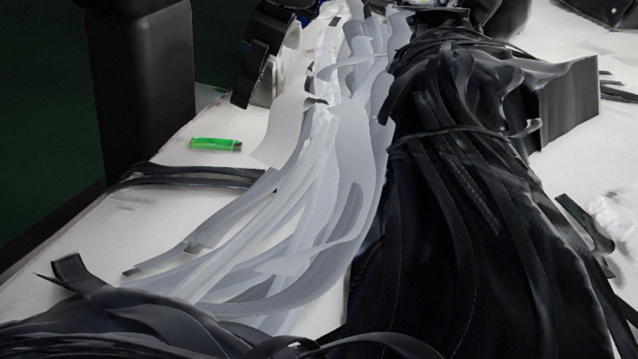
**Question:** What's the range from the camera to the black straps @ [156, 173]?
**Answer:** approximately 89.1 centimeters

**Question:** Need the farther of the spot at pixel [326, 349] and the translucent grey strips @ [296, 184] from the camera.
**Answer:** the translucent grey strips @ [296, 184]

**Question:** Is it the green lighter @ [215, 145] or the spot at pixel [364, 254] that's farther from the camera?
**Answer:** the green lighter @ [215, 145]

**Question:** Calculate the distance from the green lighter @ [215, 145] to the black straps @ [156, 173].
**Answer:** approximately 11.8 centimeters

**Question:** Pick the nearer of the spot at pixel [293, 9] and the spot at pixel [512, 113].
**Answer:** the spot at pixel [293, 9]

**Question:** closer to camera: the spot at pixel [198, 339] or the spot at pixel [486, 201]?
**Answer:** the spot at pixel [198, 339]

**Question:** How far apart are the spot at pixel [486, 201] and the translucent grey strips @ [296, 184] in real space, point to point?
**Answer:** approximately 23.8 centimeters

**Question:** The spot at pixel [148, 292] — depth?
**Answer:** approximately 59.9 centimeters

